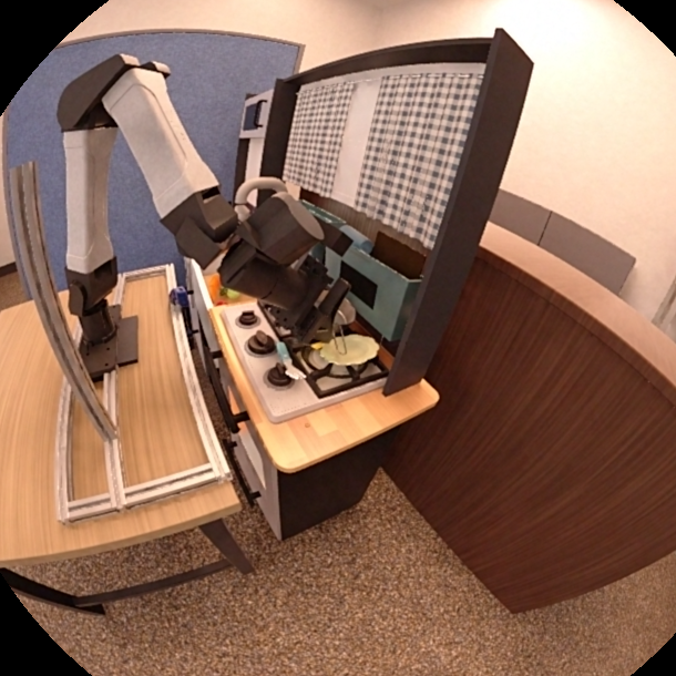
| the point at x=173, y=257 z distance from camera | 111.3 cm. |
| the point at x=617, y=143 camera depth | 79.9 cm. |
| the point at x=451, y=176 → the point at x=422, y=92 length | 16.0 cm. |
